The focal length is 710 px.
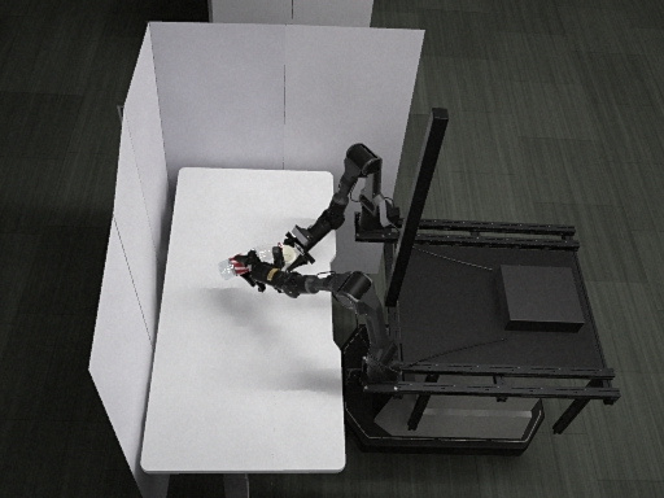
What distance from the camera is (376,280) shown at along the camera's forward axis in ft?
11.196

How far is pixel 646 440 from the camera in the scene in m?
3.026

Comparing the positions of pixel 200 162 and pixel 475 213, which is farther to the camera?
pixel 475 213

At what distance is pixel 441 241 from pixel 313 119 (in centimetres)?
65.5

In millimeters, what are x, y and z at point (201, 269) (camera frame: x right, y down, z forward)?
(-457, 70, 2474)

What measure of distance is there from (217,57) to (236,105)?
216 mm

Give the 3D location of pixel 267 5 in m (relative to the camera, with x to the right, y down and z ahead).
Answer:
(-0.321, -1.216, 3.532)

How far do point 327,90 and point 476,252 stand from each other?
80.6 centimetres

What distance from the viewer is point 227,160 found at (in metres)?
2.754

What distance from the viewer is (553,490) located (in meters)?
2.861

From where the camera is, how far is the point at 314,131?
265.9 centimetres

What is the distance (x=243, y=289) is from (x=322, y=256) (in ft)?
1.036

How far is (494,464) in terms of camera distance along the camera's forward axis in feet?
9.536

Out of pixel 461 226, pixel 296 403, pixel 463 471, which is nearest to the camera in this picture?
pixel 296 403

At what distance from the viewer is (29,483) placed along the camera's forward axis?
2716 mm

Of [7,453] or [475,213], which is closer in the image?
[7,453]

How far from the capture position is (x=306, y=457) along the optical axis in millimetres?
2101
